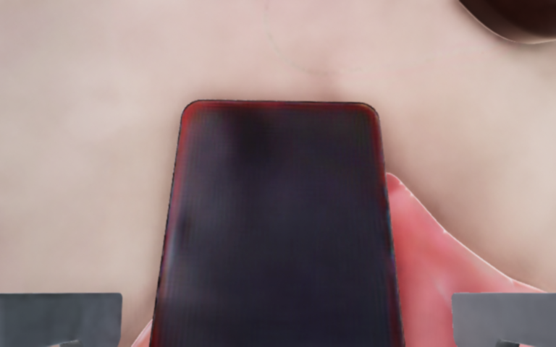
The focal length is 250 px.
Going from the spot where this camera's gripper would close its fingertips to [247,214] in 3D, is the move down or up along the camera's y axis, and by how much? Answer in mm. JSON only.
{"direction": "up", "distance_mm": 29}

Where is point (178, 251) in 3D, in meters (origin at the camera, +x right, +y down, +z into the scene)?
(-0.032, 0.025, 0.080)

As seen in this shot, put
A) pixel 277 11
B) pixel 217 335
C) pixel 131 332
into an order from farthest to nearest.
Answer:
pixel 277 11 → pixel 131 332 → pixel 217 335

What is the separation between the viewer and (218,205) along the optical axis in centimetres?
8.4

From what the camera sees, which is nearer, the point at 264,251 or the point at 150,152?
the point at 264,251

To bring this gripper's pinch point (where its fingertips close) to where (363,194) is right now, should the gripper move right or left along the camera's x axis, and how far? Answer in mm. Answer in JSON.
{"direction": "right", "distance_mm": 27}

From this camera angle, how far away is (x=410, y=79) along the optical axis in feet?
0.396

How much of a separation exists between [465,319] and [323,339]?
40 millimetres

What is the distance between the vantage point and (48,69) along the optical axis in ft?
0.324

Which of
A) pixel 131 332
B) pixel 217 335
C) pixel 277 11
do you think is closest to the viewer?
pixel 217 335

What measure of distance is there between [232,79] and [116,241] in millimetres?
81

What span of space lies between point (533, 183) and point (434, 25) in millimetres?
94

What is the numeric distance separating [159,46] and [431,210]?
0.464ft

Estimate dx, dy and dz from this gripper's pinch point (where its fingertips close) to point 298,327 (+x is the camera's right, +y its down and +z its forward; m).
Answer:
(0.004, 0.004, 0.001)

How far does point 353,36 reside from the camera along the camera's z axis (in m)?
0.119

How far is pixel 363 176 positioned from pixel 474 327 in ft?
0.166

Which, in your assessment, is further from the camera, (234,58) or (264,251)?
(234,58)

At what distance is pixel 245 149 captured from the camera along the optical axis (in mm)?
90

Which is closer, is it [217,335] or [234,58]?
[217,335]

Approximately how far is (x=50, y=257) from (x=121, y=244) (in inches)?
0.97

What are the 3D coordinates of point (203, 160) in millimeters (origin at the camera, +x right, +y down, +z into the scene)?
(-27, -5, 89)

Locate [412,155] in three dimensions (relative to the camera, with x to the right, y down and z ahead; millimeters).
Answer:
(63, -9, 117)

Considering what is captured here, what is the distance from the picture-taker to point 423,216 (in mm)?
104

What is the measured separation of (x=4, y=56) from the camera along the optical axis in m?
0.097

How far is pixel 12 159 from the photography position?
0.094 m

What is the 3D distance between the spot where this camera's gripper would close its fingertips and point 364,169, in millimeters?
54

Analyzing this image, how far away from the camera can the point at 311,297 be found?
77 millimetres
